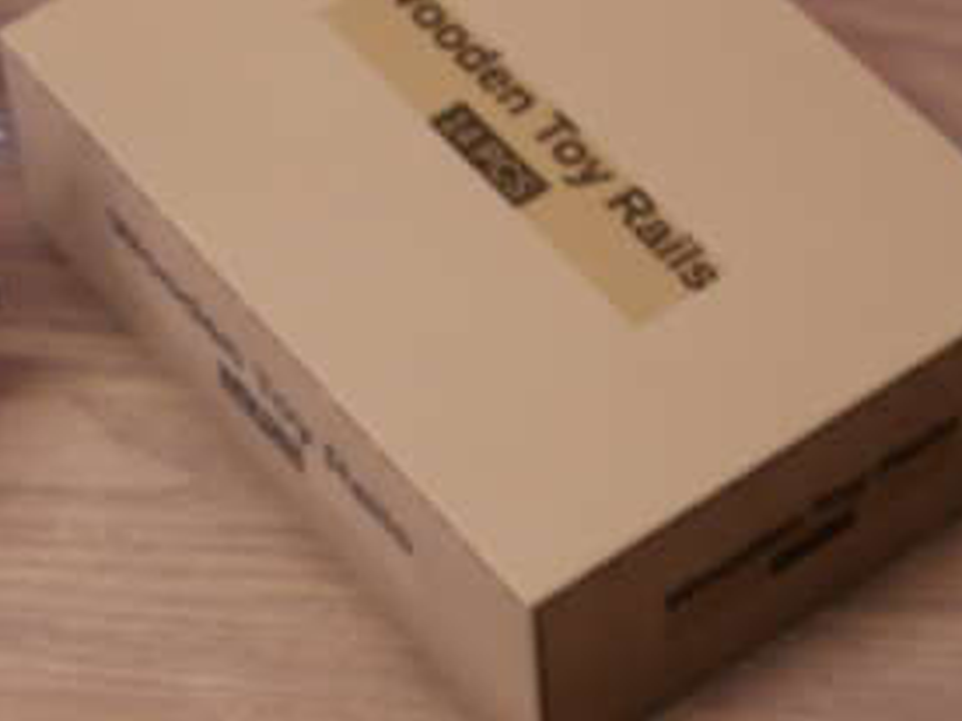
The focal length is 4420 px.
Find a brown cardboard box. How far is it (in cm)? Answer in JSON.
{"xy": [425, 82], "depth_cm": 99.0}
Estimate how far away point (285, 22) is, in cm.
100.8
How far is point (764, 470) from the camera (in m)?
0.911
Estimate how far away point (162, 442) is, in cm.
102.0
